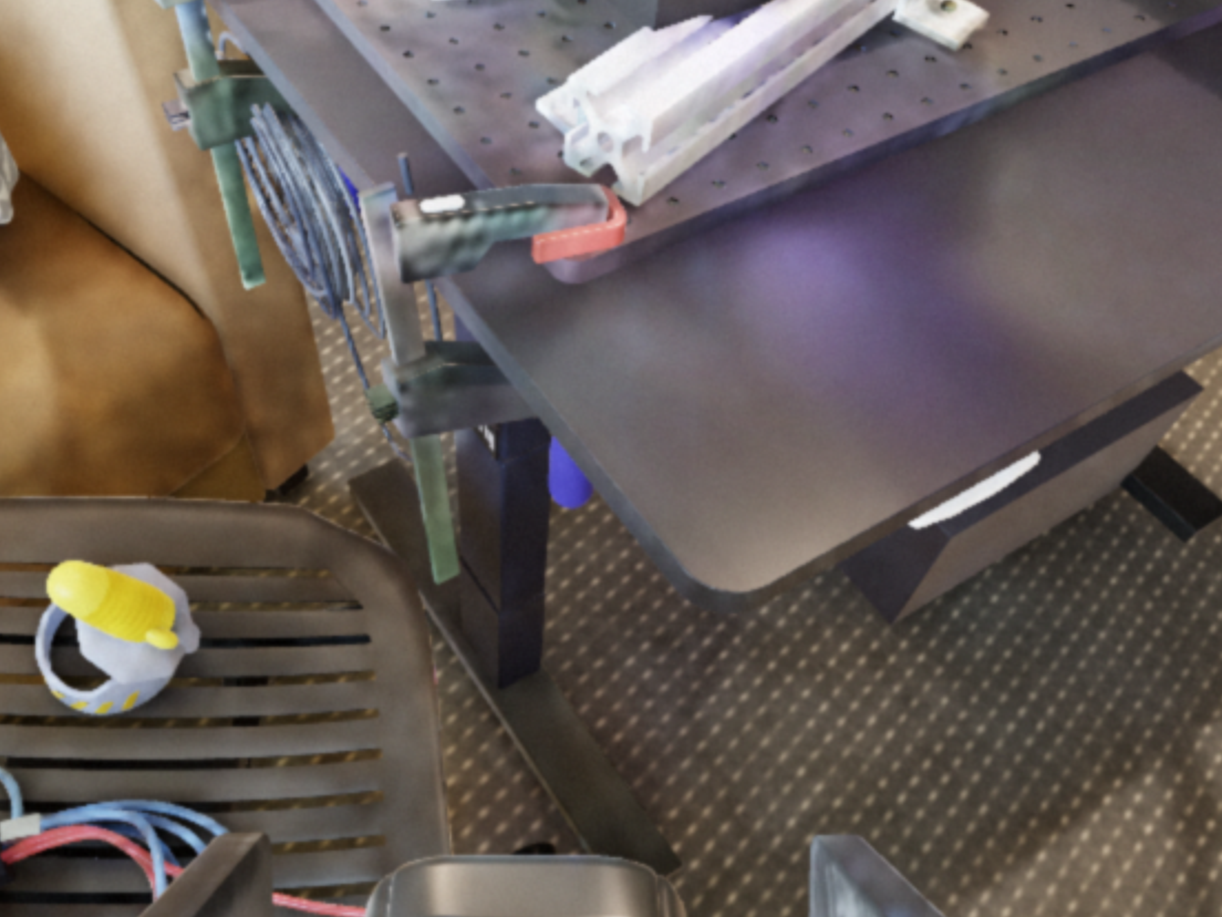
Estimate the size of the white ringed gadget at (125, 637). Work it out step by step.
Actual size ≈ 9.9 cm
Edge pixels: (37, 635), (198, 640)
Apparent size = √((198 − 37)² + (640 − 635)²) = 161 px
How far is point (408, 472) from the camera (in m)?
1.23
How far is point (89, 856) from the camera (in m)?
0.63
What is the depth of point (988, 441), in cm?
40.5
